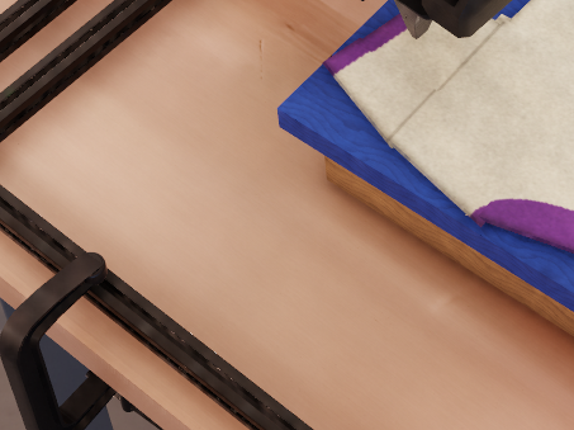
Operator: Let me know the depth of the surface at (176, 215). No need to be exact.
Robot: about 4 ft
Operator: What distance separates the surface at (36, 42) from the surface at (37, 420)? No need to be exact.
Robot: about 1 ft
Operator: Guess how far the surface at (91, 383) is from the lens. No need to be exact.
Robot: about 4 ft
Operator: What distance separates the surface at (4, 146) from the camera? No need to be exact.
Robot: about 4 ft
